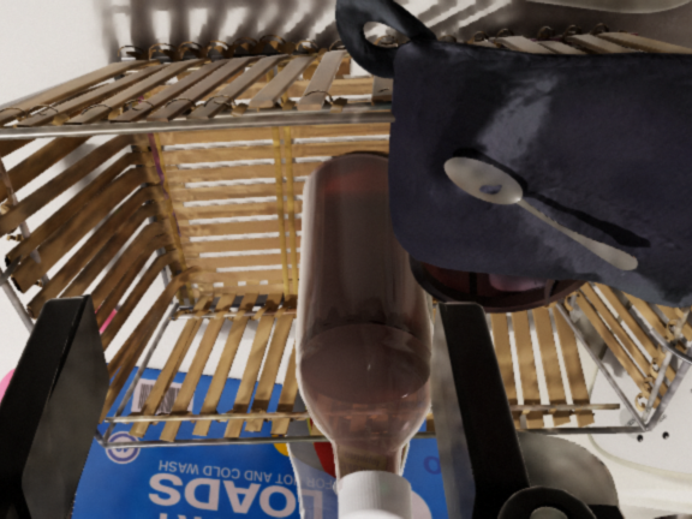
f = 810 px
Is the camera more than 66 cm away from the silver utensil at (457, 171)? no
Is the camera more than 20 cm away from the point at (485, 120)? yes
Is the camera more than 43 cm away from the brown basket at (225, 123)? no
Is the camera more than 24 cm away from the point at (227, 144)? yes
Is the camera more than 20 cm away from the point at (166, 24)? yes
Is the camera more than 5 cm away from the point at (63, 471)? yes
